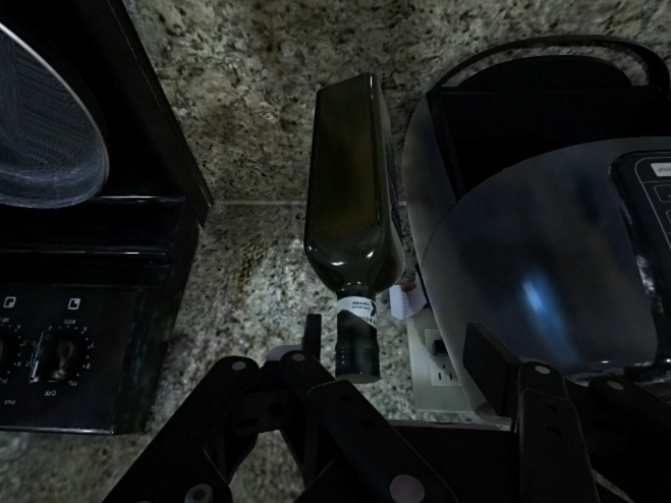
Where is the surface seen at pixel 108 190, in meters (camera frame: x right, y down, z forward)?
(-0.308, -0.082, 0.455)

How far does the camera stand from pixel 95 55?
11.68 inches

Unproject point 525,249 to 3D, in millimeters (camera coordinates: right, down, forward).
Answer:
(125, -2, 235)

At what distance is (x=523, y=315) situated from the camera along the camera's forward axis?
0.233 m

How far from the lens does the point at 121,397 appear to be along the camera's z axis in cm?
33.7

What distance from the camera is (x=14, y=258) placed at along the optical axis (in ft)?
1.411

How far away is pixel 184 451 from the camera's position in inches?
2.91

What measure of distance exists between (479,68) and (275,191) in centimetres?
31.5

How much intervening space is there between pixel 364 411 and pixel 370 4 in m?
0.354

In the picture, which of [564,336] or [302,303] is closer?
[564,336]

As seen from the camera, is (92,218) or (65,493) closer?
(65,493)

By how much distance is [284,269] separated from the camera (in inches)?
19.65

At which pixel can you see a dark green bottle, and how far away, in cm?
(360, 221), 26.6 cm

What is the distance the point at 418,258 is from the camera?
1.286ft

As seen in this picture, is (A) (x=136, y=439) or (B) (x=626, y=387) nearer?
(B) (x=626, y=387)

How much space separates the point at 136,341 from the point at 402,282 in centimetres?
33.0

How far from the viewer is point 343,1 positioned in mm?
313

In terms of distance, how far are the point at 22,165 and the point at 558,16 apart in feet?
1.978
